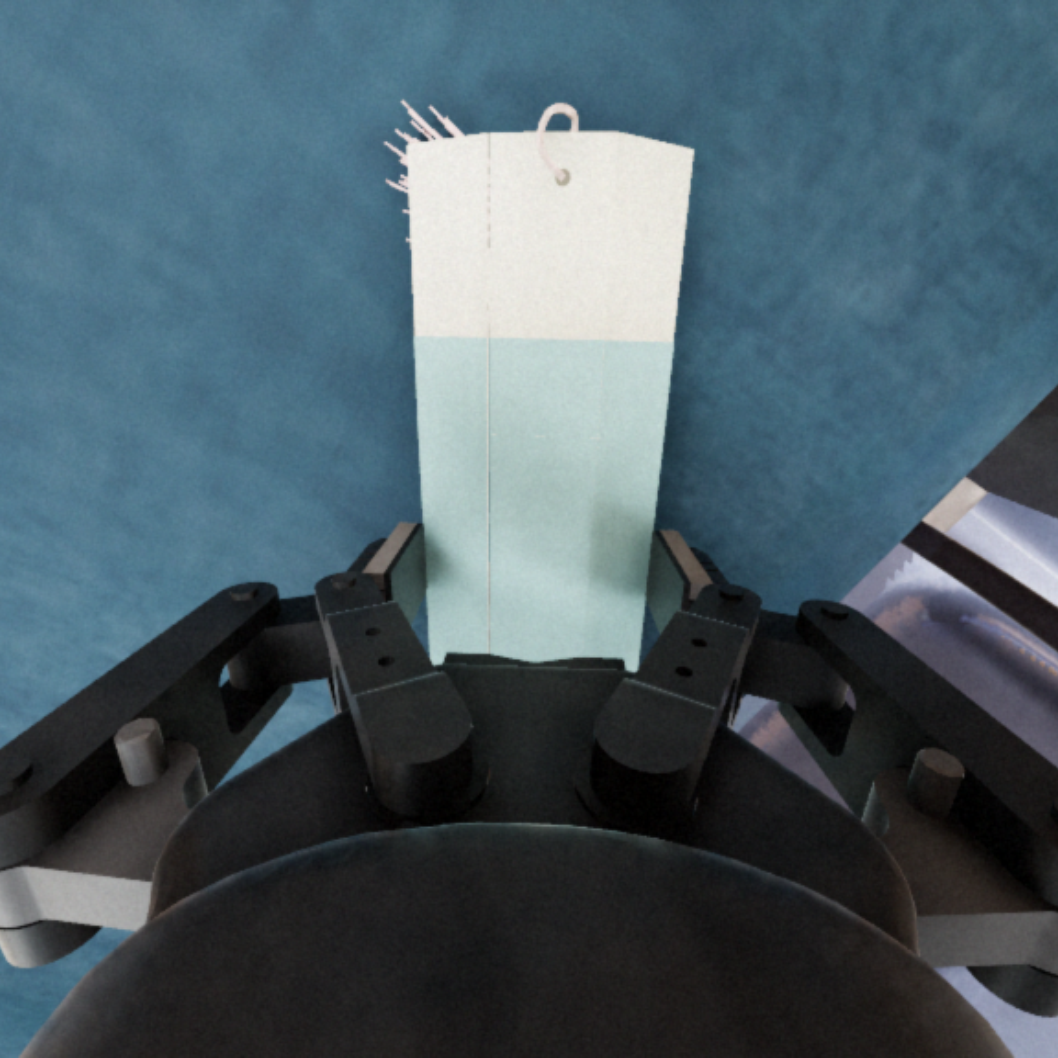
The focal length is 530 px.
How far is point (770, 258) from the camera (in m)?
0.16
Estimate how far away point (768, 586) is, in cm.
19.7
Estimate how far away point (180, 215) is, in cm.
15.5
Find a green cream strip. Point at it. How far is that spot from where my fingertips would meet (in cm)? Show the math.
Where the fingertips would meet: at (537, 558), depth ~ 15.7 cm
Green cream strip: at (605, 250), depth ~ 12.0 cm
Forward = object depth - fingertip depth = 12.0 - 15.7 = -3.7 cm
Right of the fingertips ~ 1.5 cm
Down from the fingertips ~ -7.1 cm
Total distance = sqrt(forward**2 + right**2 + down**2) = sqrt((-3.7)**2 + 1.5**2 + (-7.1)**2) = 8.1 cm
